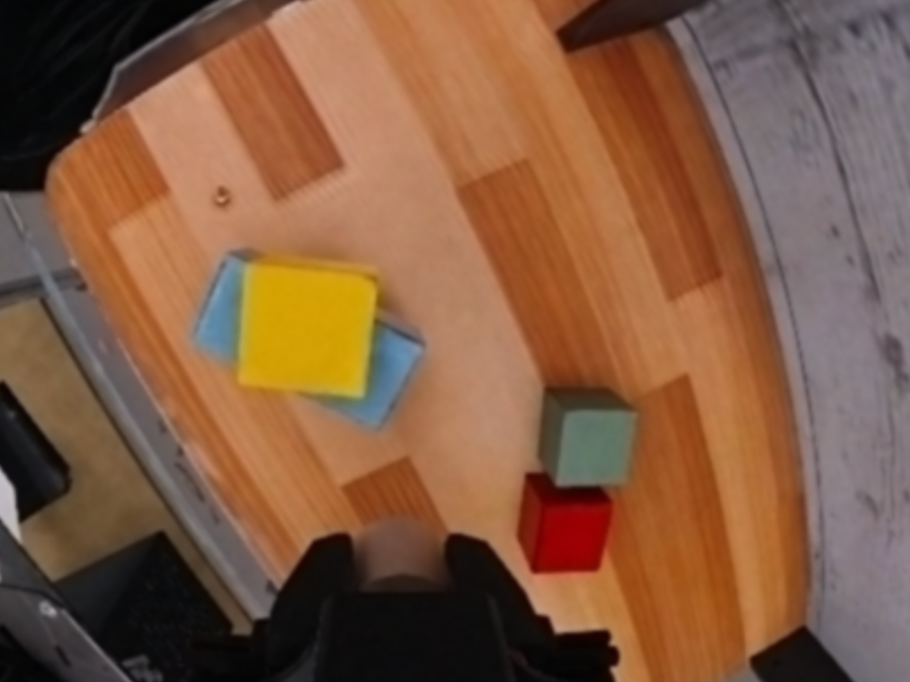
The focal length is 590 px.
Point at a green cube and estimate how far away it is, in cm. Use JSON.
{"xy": [604, 440], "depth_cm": 20.1}
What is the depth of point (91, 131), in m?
0.185
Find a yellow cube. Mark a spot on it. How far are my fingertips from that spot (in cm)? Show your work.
Where the fingertips would meet: pixel (398, 566), depth ≈ 16.6 cm
Yellow cube: pixel (287, 298), depth ≈ 12.5 cm
Ahead = object depth - fingertip depth = 12.5 - 16.6 = -4.1 cm
Right of the fingertips ≈ -2.5 cm
Down from the fingertips ≈ -6.8 cm
Distance = √(ahead² + right² + down²) = √((-4.1)² + (-2.5)² + (-6.8)²) = 8.3 cm
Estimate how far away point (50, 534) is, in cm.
66.2
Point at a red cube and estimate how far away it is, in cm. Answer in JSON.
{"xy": [555, 532], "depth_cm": 21.2}
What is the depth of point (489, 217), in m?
0.201
